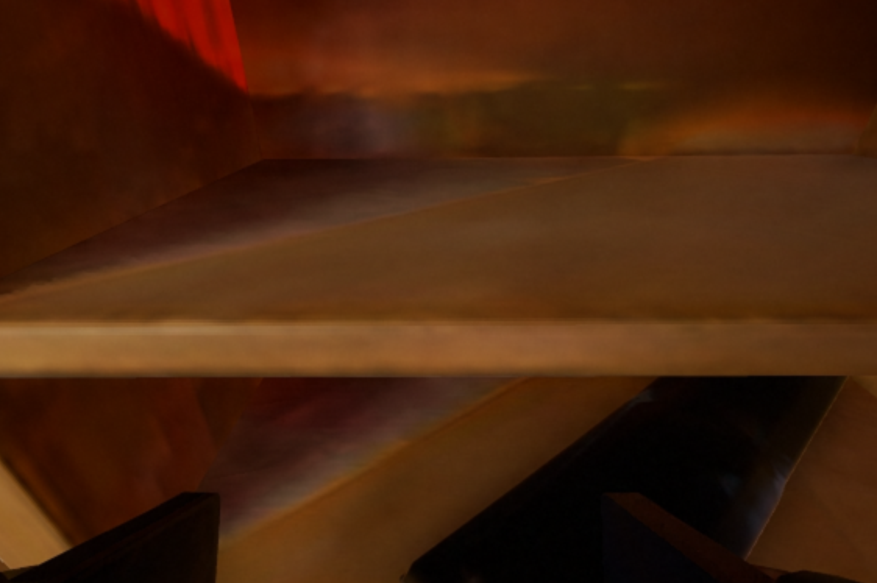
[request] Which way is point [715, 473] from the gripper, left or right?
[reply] Right for point [715, 473].
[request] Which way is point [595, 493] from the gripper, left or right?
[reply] Right for point [595, 493].
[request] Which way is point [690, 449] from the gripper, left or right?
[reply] Right for point [690, 449].
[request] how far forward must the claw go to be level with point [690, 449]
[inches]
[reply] Close to 0.7 inches.
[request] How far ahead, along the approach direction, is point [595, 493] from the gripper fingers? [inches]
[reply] 0.2 inches forward.
